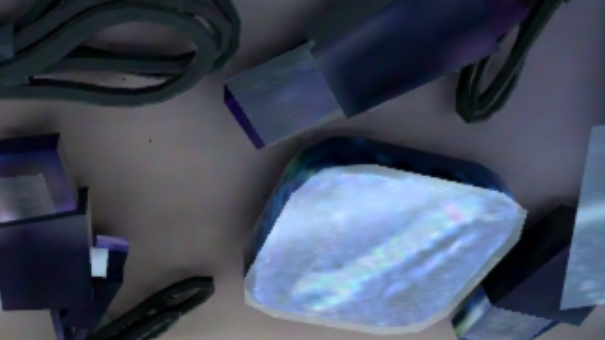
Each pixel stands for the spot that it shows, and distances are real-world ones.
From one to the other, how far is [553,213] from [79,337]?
0.296 feet

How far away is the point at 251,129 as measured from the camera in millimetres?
90

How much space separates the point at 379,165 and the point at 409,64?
19 mm

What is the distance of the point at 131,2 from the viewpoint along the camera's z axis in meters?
0.071

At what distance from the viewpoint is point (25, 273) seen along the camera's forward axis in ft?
0.336

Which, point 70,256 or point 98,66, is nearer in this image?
point 98,66

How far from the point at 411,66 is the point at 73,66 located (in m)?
0.045

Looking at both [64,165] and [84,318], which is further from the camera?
[84,318]

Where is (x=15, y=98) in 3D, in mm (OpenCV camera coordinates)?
(-38, -9, 78)

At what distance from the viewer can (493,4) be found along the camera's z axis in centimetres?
8.2

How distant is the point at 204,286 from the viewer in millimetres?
119

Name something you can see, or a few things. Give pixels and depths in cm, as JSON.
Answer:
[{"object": "small case", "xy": [379, 200], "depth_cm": 10.2}]

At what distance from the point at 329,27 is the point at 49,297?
0.069m

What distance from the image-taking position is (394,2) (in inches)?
3.07

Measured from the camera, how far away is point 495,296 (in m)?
0.126

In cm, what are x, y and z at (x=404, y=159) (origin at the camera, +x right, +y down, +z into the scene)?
(1.5, -0.2, 10.2)

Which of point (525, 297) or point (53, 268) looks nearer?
point (53, 268)

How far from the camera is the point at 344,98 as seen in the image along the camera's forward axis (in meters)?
0.087
